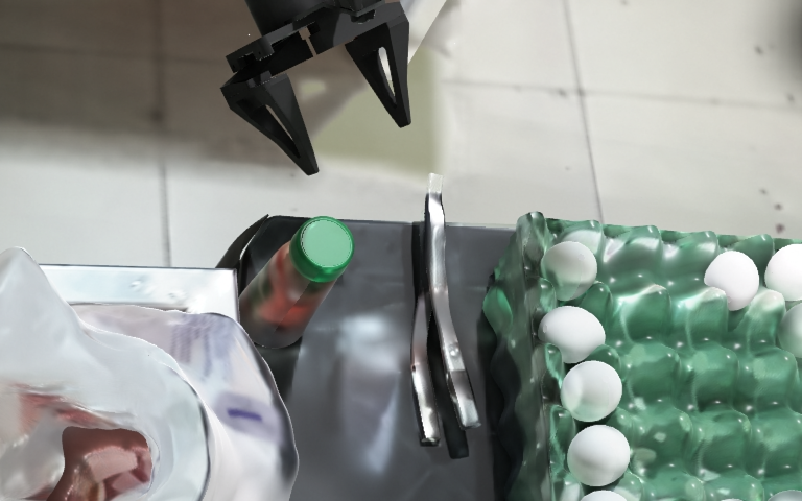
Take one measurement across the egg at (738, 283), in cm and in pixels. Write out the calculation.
Physical size ≈ 4.3 cm
Edges: (715, 257), (752, 298)
Apparent size = √((752 - 715)² + (298 - 257)²) = 55 px
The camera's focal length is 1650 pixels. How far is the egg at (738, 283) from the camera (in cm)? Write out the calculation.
Depth = focal length × physical size / apparent size = 1650 × 4.3 / 55 = 129.0 cm
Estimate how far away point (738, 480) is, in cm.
121.1
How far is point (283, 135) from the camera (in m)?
1.17
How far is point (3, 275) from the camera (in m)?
0.82
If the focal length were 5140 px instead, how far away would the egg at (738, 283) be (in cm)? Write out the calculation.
Depth = focal length × physical size / apparent size = 5140 × 4.3 / 55 = 401.9 cm
